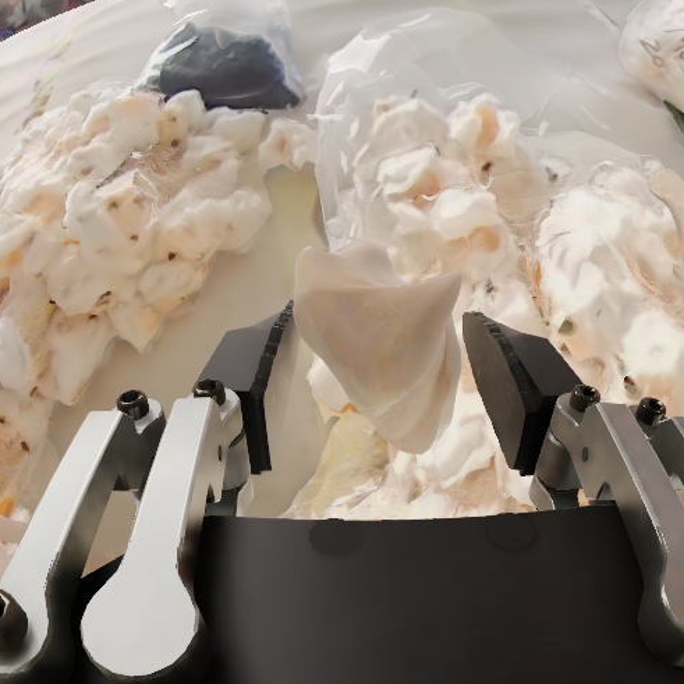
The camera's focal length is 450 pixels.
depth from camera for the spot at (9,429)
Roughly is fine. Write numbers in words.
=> twenty-five centimetres
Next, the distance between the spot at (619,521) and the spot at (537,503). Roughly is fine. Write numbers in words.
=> three centimetres
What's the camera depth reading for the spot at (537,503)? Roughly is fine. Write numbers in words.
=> eight centimetres
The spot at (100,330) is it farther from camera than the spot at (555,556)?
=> yes
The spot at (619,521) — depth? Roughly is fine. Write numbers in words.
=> four centimetres
